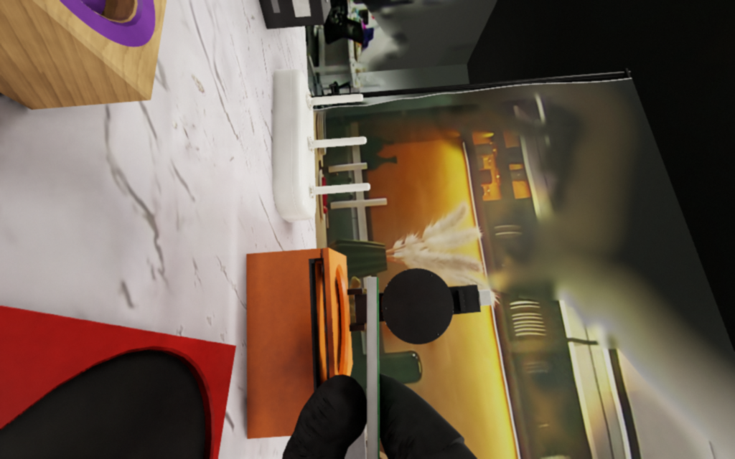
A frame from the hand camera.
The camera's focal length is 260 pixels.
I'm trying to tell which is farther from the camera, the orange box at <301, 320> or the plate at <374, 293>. That would be the orange box.
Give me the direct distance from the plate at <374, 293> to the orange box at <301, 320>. It's about 6.6 inches.
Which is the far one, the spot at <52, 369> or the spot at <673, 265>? the spot at <673, 265>
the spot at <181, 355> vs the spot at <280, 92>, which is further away The spot at <280, 92> is the farther one.
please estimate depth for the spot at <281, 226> The camera is 13.9 inches from the spot at <281, 226>.
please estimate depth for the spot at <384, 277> Roughly 31.7 inches.
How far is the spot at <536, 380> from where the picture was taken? That's 28.7 inches.
